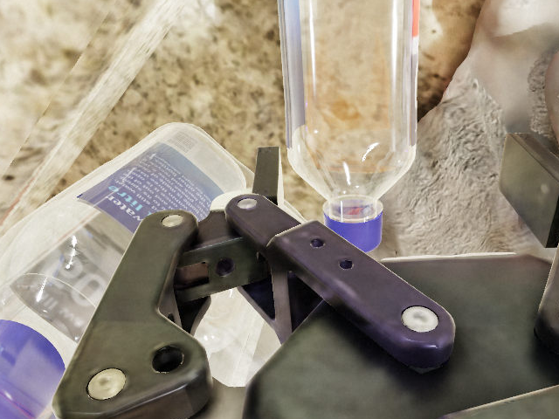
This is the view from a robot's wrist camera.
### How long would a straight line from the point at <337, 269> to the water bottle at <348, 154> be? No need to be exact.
around 12 centimetres

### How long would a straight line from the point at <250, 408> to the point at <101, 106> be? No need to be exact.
around 23 centimetres

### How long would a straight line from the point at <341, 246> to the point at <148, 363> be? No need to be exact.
around 4 centimetres

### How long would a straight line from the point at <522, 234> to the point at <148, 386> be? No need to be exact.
around 23 centimetres

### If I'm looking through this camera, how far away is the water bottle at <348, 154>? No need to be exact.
around 20 centimetres

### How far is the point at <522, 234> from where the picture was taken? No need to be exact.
around 24 centimetres

